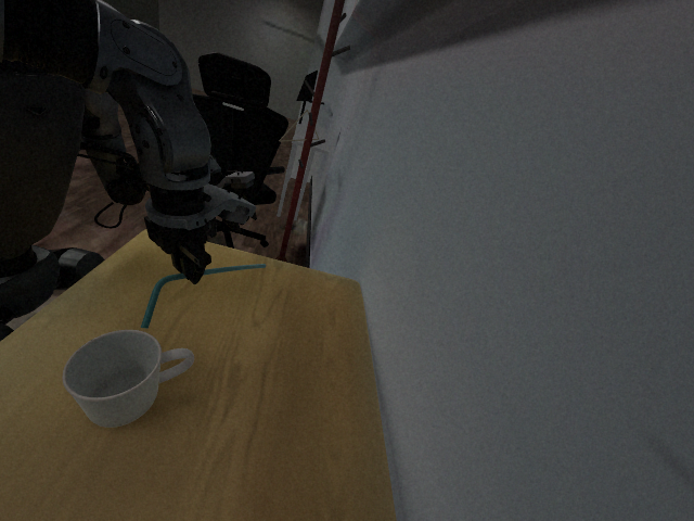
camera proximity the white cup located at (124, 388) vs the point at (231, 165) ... white cup located at (124, 388)
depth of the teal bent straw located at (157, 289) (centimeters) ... 27.1
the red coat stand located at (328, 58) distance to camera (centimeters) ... 113.2
